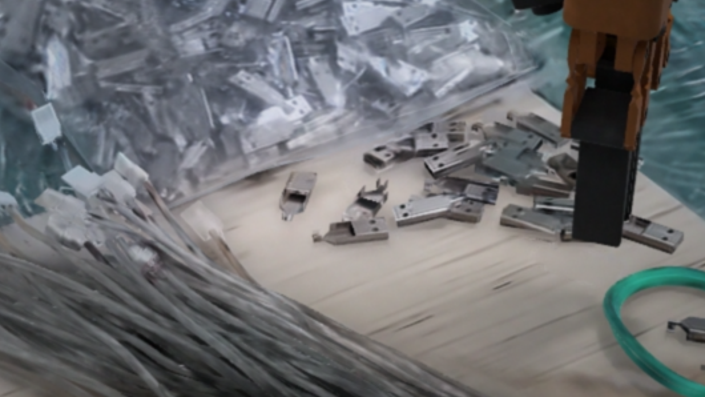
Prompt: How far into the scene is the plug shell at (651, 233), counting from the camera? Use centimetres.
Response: Approximately 108.1 cm

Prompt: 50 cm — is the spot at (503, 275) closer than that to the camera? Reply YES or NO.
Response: NO

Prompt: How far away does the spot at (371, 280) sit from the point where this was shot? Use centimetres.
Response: Approximately 112.1 cm

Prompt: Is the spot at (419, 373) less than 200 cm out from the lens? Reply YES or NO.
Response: YES

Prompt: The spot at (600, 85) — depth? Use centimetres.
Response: Approximately 106.2 cm

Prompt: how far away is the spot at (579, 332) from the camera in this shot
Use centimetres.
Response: Approximately 109.5 cm

